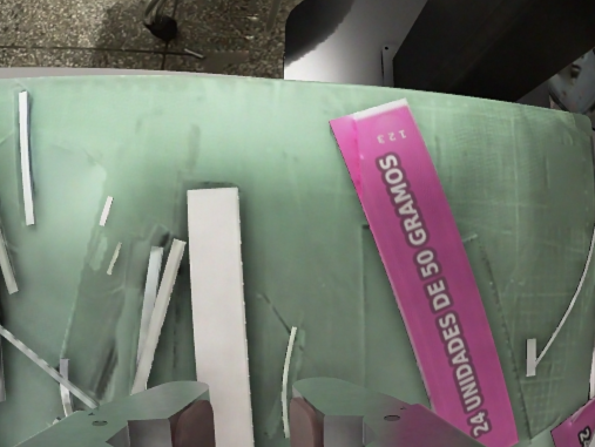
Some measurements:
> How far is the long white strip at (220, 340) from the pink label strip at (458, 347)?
Around 4.9 in.
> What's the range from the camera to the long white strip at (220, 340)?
8.5 in or so.
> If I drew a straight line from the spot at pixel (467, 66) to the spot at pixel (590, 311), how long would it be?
Around 13.1 in.
